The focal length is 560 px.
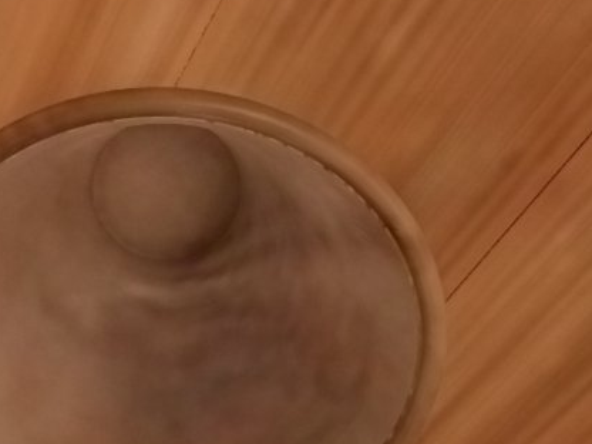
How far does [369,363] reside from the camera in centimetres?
12.9

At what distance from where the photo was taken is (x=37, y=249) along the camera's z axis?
149mm

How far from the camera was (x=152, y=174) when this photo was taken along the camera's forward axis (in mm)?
211

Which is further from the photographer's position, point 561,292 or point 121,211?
point 561,292

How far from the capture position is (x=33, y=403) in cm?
12.7

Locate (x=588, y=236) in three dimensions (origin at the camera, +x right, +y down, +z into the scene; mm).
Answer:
(115, 9, 265)

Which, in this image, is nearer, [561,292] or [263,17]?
[263,17]

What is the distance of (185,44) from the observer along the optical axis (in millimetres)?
203

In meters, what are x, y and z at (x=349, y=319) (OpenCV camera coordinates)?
(0.011, 0.024, 0.137)

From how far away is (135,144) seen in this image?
20.6 centimetres

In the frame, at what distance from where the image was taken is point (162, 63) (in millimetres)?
203

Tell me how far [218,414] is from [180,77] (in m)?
0.122

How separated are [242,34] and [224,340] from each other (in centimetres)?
10.9

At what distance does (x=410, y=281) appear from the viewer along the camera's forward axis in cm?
10.6

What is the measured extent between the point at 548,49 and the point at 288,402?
16.5 centimetres

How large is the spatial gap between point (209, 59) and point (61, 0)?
5.5 cm
